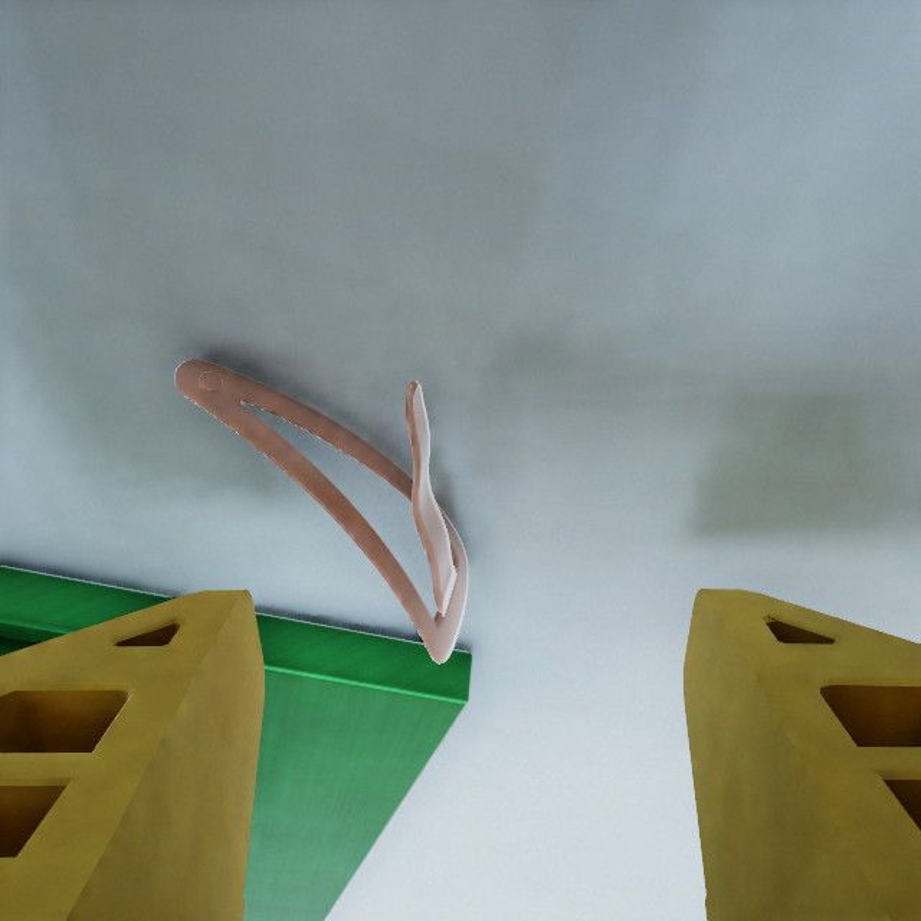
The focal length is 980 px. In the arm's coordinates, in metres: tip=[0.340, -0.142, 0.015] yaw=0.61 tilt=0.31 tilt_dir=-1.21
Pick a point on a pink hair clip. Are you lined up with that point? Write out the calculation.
Pink hair clip: pixel (442, 541)
Spot straight below the gripper: (483, 498)
Error right in the image ~ -0.004 m
Error up in the image ~ 0.001 m
Image right, in the arm's axes = (cos(yaw), sin(yaw)) = (cos(0.61), sin(0.61)) = (0.820, 0.573)
Image up, in the arm's axes = (-sin(yaw), cos(yaw)) = (-0.573, 0.820)
Move = error right * image right + error up * image up = -0.004 * (0.820, 0.573) + 0.001 * (-0.573, 0.820) = (-0.004, -0.001) m
Goal = tip + move = (0.340, -0.142) + (-0.004, -0.001) = (0.336, -0.143) m
Length of the move = sqrt((-0.004)**2 + (-0.001)**2) = 0.004 m
Lined up (within 0.02 m)? 0.004 < 0.02, so yes
